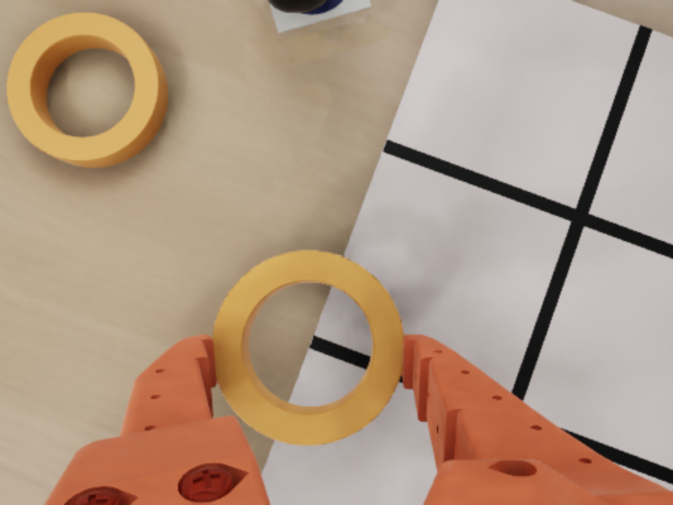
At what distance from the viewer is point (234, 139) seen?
0.551 feet

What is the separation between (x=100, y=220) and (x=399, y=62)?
3.85 inches

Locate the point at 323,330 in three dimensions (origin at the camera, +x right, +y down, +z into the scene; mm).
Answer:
(-3, 22, 162)

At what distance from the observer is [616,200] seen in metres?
0.16

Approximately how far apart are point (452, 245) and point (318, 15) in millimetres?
77

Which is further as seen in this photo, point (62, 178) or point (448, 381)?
point (62, 178)

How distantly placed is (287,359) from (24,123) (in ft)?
0.32

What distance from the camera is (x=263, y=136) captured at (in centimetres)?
16.8

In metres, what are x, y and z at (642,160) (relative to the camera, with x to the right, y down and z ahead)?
(0.087, -0.026, 0.164)

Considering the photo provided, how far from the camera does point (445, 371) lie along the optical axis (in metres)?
0.10

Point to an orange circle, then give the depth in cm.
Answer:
[349, 280], 12.5 cm

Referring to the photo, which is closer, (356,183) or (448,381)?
(448,381)

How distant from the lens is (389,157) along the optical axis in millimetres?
164

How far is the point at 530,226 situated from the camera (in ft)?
0.54

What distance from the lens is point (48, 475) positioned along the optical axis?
0.16 metres

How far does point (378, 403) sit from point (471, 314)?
0.165 ft

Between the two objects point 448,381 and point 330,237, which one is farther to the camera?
point 330,237

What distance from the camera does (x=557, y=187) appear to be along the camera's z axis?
0.16m
